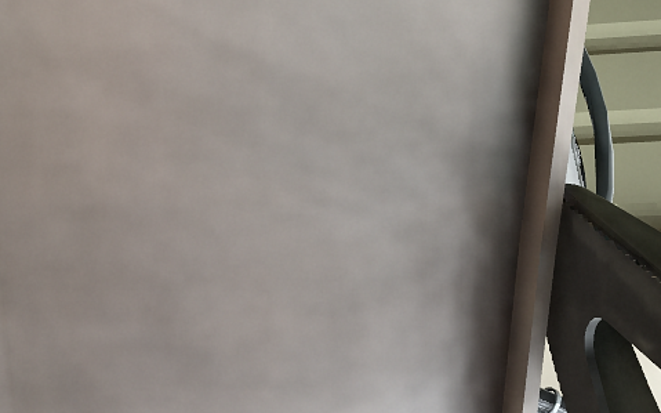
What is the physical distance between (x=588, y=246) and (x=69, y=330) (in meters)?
0.070

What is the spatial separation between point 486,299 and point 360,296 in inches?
0.71

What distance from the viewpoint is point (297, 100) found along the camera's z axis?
9.8cm

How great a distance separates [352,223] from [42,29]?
1.93 inches

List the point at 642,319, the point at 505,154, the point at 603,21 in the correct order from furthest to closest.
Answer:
the point at 603,21
the point at 505,154
the point at 642,319

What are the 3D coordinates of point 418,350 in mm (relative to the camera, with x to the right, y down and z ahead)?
(13, 21, 110)

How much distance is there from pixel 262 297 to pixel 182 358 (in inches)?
0.59

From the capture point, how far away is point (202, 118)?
9.7 centimetres

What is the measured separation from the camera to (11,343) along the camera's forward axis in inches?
4.04

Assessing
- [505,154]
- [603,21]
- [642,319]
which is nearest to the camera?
[642,319]

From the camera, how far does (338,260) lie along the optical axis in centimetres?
10.5

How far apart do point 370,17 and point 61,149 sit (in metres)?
0.045

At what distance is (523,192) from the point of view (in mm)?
105

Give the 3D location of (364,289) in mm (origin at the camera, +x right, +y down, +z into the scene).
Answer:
(5, 12, 107)

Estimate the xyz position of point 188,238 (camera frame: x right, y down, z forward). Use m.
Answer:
(-0.020, 0.004, 0.101)

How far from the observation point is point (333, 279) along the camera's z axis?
106mm

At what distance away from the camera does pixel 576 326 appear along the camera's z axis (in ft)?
0.319

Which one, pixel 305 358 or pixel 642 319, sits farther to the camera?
pixel 305 358

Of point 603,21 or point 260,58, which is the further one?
point 603,21

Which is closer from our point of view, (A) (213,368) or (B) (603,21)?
(A) (213,368)

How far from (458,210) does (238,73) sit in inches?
1.42

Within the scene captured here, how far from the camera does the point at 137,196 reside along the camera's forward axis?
9.9 cm

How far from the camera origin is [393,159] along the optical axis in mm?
102
